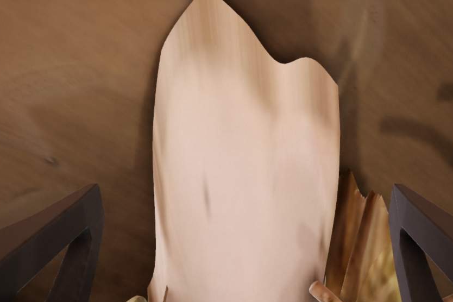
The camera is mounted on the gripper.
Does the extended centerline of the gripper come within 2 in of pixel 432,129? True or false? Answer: False
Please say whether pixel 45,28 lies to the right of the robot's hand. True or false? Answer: False
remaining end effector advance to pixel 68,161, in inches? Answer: Around 1.8 in
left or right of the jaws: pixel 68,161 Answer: Left
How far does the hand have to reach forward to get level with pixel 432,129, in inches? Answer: Around 3.4 in
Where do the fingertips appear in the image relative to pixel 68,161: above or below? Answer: Below
